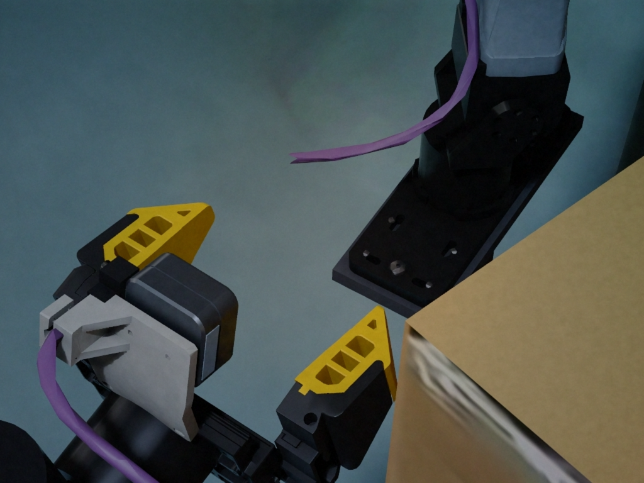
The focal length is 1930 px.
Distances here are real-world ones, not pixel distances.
Tell me how far it is between the point at (120, 277) and the point at (422, 287). A rough figure will do.
The distance is about 20 inches.
Which is nearer to us in this shot, the point at (120, 277) or the point at (422, 287)?
The point at (120, 277), it seems.
Is distance camera to the point at (471, 78) smaller than 30 inches? Answer yes or no.
no
Please identify which of the point at (624, 446) and the point at (476, 17) is nearest the camera.
That's the point at (624, 446).
